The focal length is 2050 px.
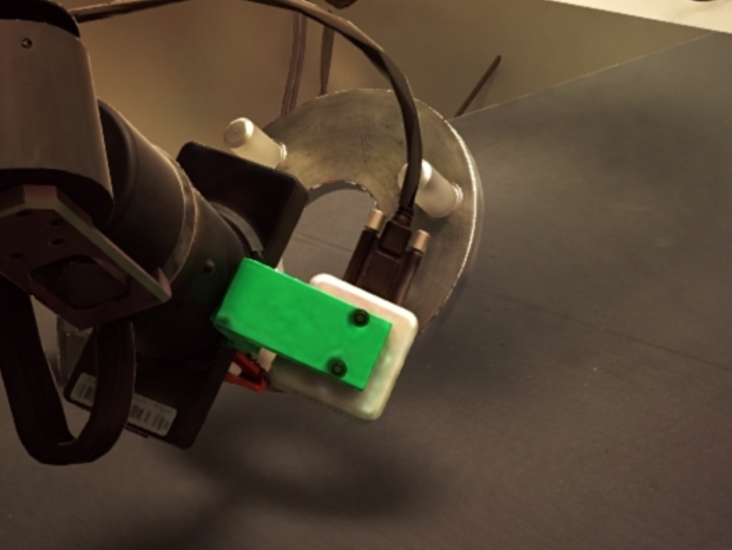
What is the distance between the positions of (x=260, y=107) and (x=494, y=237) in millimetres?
1178

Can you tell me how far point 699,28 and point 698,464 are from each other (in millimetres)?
1053

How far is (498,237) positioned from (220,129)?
123.6 centimetres

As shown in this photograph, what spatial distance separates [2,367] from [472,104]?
146.2 cm

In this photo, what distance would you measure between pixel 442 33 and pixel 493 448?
1228 mm

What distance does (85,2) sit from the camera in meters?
2.414

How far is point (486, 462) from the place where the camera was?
2.893 feet

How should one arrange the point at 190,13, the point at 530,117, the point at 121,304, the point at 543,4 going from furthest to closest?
the point at 190,13
the point at 543,4
the point at 530,117
the point at 121,304

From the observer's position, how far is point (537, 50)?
2010 millimetres

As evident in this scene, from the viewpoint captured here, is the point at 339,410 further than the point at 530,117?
No

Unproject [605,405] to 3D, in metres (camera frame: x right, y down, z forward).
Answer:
(0.109, 0.059, 0.939)

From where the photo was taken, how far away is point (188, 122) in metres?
2.383

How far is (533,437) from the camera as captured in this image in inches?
35.66

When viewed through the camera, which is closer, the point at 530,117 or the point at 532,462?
the point at 532,462

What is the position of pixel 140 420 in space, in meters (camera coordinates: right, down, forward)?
(-0.081, 0.052, 0.734)

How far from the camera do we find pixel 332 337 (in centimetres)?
70.9

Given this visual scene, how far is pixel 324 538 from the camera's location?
0.815 meters

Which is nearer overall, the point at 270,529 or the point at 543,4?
the point at 270,529

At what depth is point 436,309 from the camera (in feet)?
2.634

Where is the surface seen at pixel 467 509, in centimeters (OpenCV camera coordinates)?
(4.1, 9.6, 84.1)

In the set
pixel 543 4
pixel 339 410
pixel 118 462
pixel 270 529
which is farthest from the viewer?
pixel 543 4

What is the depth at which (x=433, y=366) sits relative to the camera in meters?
0.976

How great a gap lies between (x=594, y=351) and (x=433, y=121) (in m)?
0.203
